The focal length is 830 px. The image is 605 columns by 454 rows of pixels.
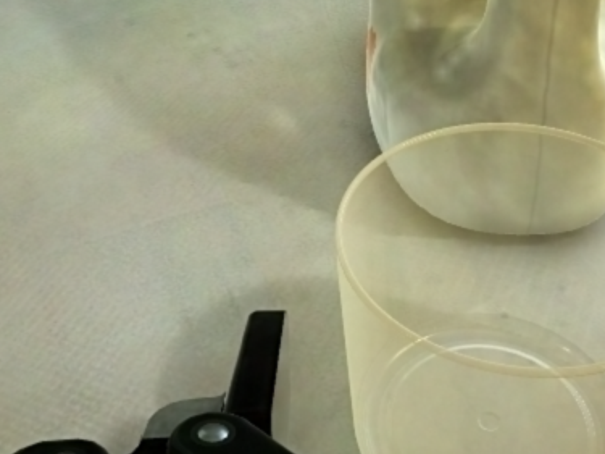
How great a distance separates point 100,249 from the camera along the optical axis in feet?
0.775

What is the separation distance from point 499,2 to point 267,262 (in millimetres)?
93

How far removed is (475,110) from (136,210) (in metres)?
0.106

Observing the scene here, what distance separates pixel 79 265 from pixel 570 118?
0.135 metres

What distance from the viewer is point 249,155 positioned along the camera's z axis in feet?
0.876

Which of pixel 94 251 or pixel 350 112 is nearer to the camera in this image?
pixel 94 251

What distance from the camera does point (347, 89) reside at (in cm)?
29.5

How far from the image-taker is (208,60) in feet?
1.019

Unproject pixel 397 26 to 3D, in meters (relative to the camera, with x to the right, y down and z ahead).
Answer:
(0.027, -0.057, 0.235)

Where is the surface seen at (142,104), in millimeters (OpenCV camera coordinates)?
(-55, -43, 290)

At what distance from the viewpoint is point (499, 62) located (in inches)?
7.46

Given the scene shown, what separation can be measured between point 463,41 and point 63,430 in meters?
0.136

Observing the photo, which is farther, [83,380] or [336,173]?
[336,173]

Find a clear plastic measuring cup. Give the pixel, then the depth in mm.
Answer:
(557,320), 198 mm

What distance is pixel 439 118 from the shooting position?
210mm

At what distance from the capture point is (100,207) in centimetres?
24.9

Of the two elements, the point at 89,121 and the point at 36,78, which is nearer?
the point at 89,121

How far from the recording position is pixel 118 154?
0.881ft
